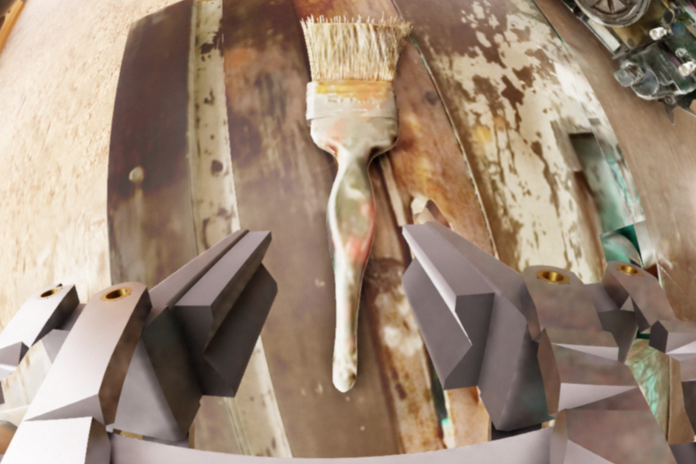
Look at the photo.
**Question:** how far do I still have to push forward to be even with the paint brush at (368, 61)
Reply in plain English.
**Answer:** Something like 98 millimeters.

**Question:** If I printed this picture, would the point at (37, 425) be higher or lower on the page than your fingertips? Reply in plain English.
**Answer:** In the picture, the point at (37, 425) appears lower than the fingertips.

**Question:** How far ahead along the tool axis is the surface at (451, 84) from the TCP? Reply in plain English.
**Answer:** Approx. 108 millimeters.

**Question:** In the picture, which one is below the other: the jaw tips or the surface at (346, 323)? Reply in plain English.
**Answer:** In the picture, the surface at (346, 323) is below the jaw tips.

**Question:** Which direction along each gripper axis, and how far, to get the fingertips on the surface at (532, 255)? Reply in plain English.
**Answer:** In the end effector's frame, the offset from the fingertips to the surface at (532, 255) is 112 millimeters to the right, 18 millimeters down and 55 millimeters forward.

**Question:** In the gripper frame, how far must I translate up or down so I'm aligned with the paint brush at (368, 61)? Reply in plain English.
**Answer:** 92 millimeters up in the tool frame.

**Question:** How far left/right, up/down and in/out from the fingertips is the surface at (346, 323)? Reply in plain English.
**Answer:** Move the gripper 3 millimeters to the right, 44 millimeters down and 33 millimeters forward.

